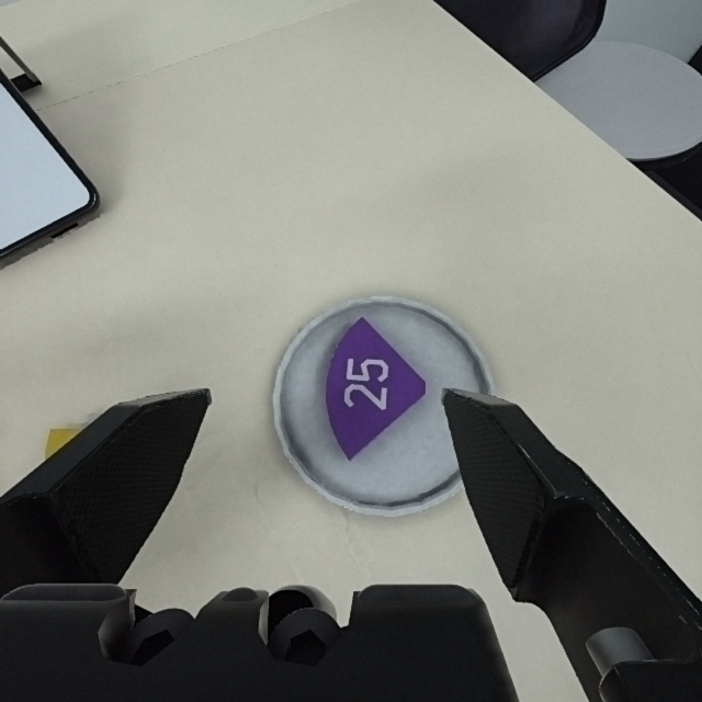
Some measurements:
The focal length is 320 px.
[INFO] width across the purple slice near (354, 388): 4.7 centimetres.
